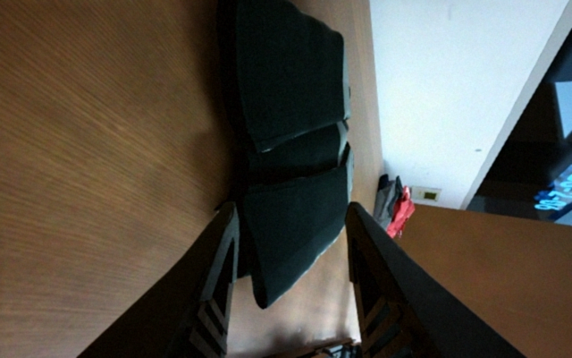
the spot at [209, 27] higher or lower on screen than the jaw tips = Higher.
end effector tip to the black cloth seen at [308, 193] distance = 13.7 centimeters.
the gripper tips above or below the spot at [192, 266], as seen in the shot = Above.
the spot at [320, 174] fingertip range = 15.5 centimeters.
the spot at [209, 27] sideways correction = 5.8 centimeters to the left.
